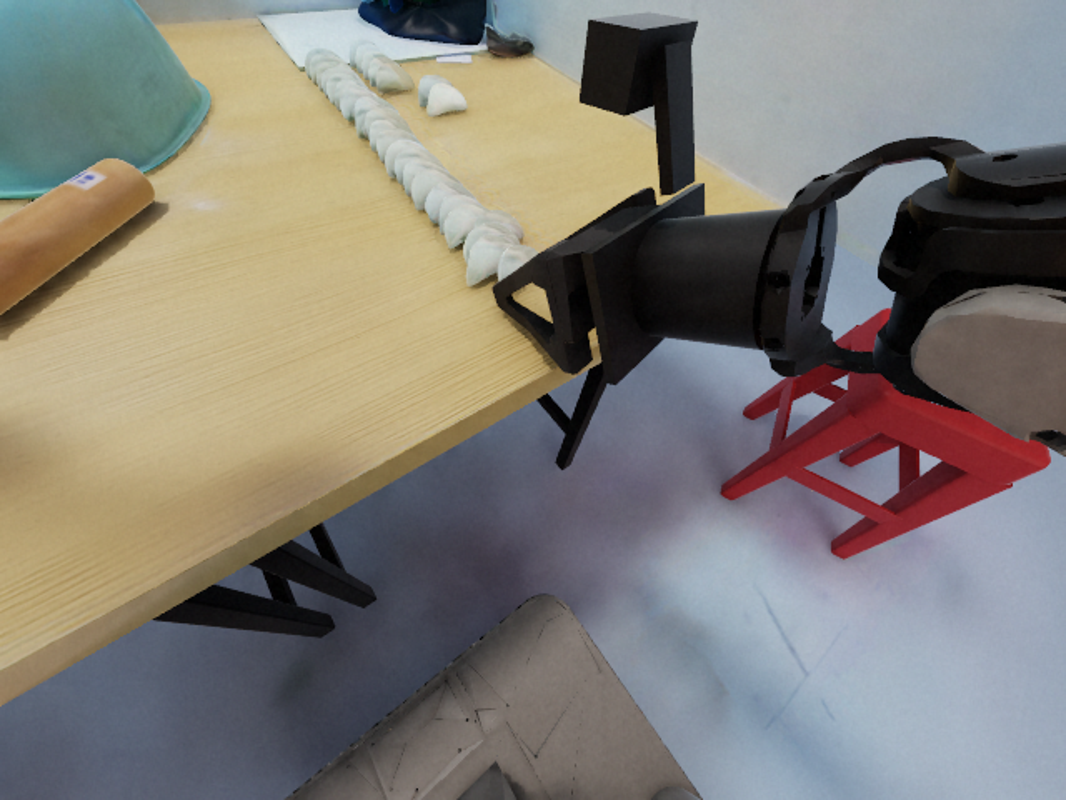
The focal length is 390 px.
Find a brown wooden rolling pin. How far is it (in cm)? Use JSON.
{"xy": [24, 247], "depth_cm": 21.7}
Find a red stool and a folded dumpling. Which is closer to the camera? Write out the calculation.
Red stool: at (851, 427), depth: about 70.5 cm
Folded dumpling: at (487, 259), depth: about 26.7 cm
Depths: 26.7 < 70.5
Closer to the camera: folded dumpling
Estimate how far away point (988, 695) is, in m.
0.822
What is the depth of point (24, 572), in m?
0.156
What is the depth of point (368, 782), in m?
0.478
